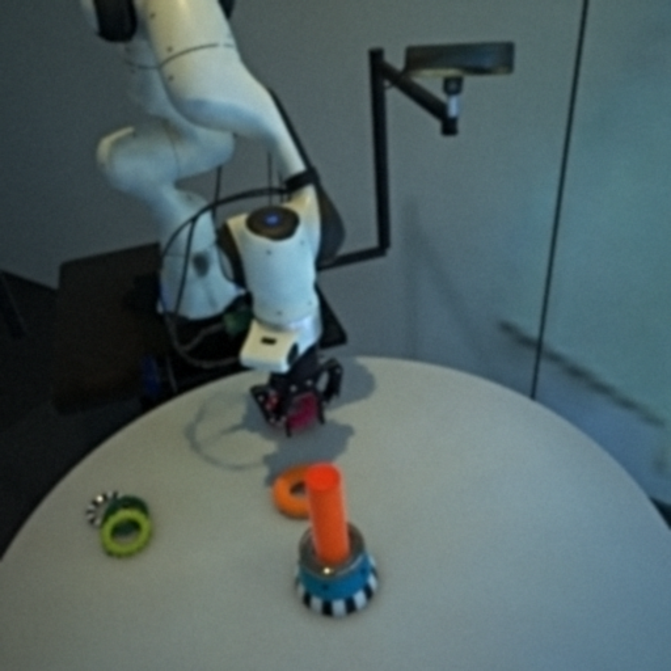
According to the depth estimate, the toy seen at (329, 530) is 76.1 cm from the camera.
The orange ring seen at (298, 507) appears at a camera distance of 92.2 cm.
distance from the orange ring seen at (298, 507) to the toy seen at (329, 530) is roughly 16.8 cm
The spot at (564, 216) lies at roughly 175.7 cm from the camera.
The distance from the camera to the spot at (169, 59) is 84.9 cm.
